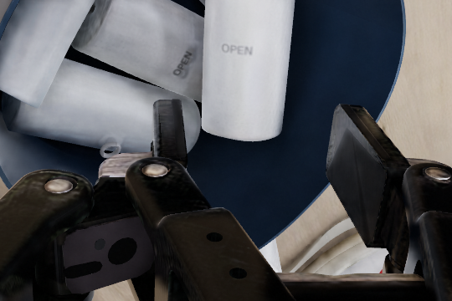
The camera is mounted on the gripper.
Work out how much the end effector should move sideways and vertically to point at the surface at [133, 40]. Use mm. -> Left 34 millimetres, up 0 millimetres.
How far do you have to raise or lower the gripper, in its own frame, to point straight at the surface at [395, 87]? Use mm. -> Down 61 millimetres.
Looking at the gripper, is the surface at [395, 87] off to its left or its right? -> Right.
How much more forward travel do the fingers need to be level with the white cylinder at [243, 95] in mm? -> 65 millimetres.
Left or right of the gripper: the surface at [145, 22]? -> Left.
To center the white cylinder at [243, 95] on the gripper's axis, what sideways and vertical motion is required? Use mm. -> Right 7 millimetres, down 17 millimetres.
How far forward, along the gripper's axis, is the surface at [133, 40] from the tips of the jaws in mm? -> 80 millimetres.
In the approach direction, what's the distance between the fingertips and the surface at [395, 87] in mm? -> 177 millimetres.
